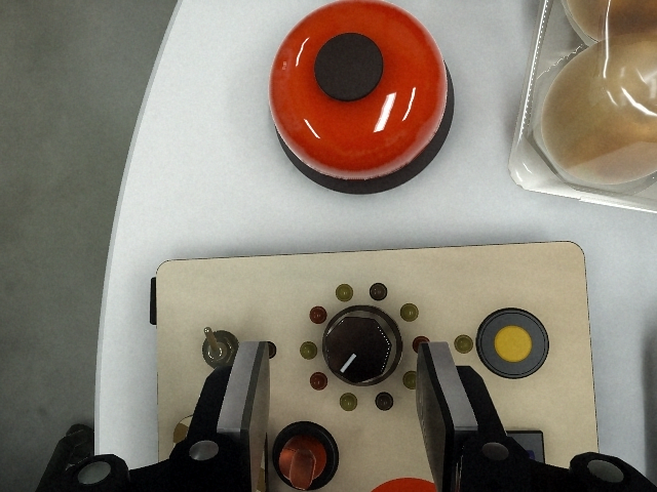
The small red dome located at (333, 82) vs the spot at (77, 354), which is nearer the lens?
The small red dome located at (333, 82)
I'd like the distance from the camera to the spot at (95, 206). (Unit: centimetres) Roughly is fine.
105 centimeters
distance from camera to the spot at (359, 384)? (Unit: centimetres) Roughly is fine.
20 centimeters
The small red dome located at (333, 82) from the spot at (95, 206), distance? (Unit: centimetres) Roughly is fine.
95 centimeters
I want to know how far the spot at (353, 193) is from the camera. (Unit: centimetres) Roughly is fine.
23 centimeters
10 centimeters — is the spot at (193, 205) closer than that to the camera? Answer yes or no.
No
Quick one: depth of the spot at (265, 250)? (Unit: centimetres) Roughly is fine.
24 centimeters
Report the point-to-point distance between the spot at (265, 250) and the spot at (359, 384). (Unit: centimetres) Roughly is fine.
7 centimeters
